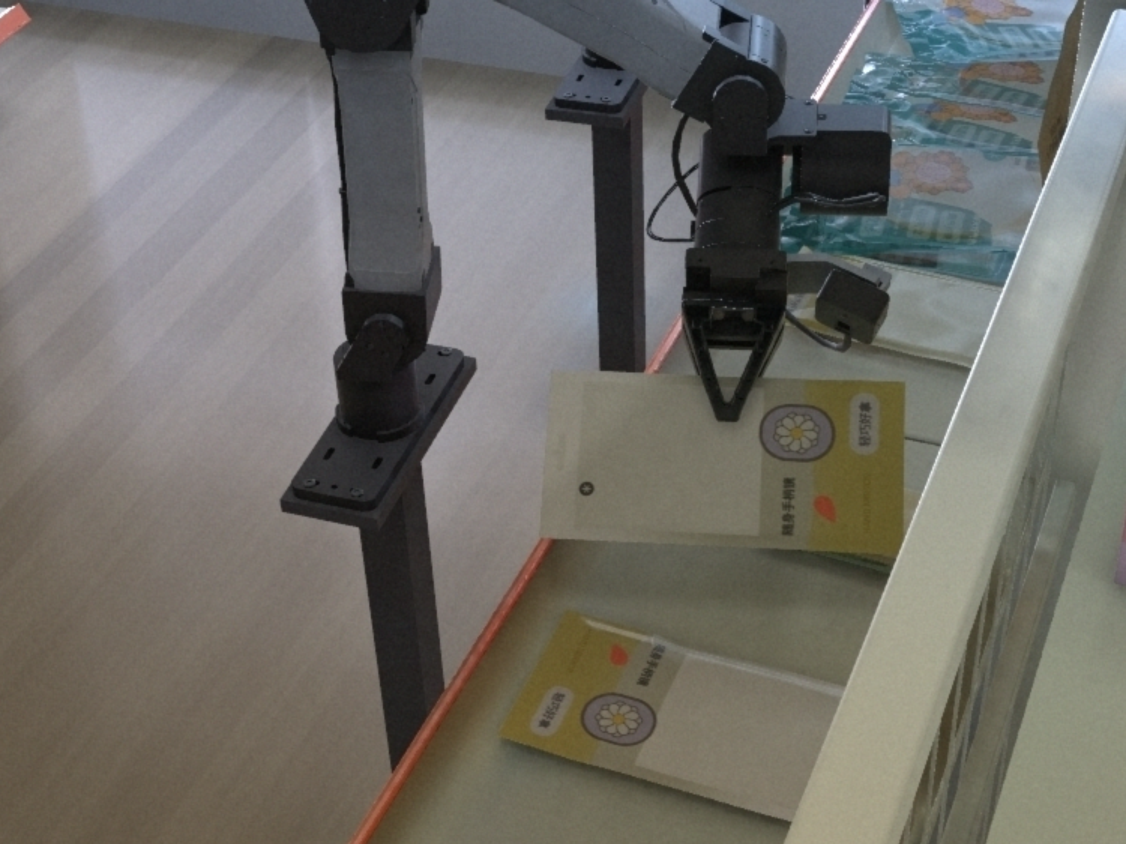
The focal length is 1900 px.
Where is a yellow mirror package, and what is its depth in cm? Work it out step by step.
Location: (623, 437)
Edge pixels: (545, 452), (903, 468)
Size in the image = √((903 − 545)² + (468 − 452)²) = 358 px
Physical size ≈ 22.9 cm
Depth = focal length × physical size ÷ size in the image = 1900 × 22.9 ÷ 358 = 121.5 cm
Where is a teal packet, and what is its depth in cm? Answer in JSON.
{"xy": [838, 250], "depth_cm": 161.6}
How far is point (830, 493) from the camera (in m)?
1.21
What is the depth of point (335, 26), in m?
1.23
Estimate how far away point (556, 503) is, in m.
1.23
